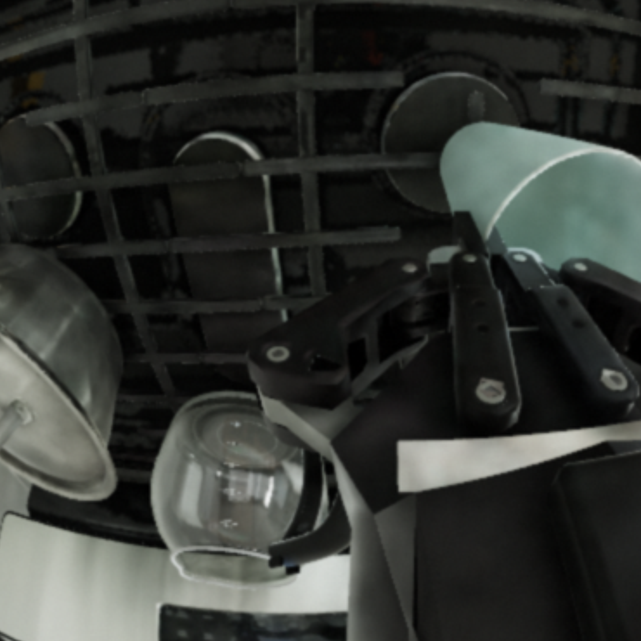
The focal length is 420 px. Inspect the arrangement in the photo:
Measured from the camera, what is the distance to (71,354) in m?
0.247

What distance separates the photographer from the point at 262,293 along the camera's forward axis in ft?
1.119

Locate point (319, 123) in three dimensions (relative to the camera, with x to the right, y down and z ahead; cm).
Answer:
(-0.5, -14.4, 28.7)

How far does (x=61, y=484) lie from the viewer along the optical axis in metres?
0.304

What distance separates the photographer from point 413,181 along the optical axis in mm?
282

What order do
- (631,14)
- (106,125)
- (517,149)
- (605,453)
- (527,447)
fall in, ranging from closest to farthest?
(605,453), (527,447), (517,149), (631,14), (106,125)

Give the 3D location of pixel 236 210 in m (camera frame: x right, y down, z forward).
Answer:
(-0.063, -0.078, 0.298)

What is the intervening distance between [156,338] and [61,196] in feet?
0.561

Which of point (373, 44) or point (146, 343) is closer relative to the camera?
point (373, 44)

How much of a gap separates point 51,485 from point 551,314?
1.290ft

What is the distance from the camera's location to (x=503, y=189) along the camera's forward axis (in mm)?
127

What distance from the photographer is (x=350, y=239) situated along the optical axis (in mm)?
274

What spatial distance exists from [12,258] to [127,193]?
0.116 metres

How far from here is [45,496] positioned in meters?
0.472

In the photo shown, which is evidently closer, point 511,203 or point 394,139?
point 511,203

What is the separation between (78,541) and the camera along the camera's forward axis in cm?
41.2

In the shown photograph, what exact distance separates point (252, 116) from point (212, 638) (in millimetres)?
481
